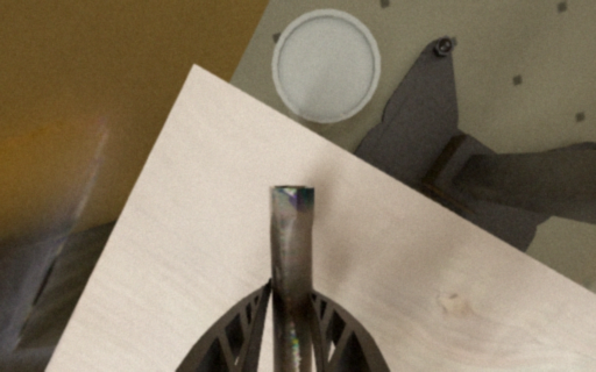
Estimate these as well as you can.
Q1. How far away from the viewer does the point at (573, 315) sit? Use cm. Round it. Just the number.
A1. 19

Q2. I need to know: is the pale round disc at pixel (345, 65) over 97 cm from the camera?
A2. Nope

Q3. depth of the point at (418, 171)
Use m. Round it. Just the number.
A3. 0.85

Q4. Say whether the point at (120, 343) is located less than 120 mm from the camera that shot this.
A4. Nope

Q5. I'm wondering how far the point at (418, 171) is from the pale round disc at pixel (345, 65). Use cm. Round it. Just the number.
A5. 54

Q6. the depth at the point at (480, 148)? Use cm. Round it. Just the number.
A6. 77

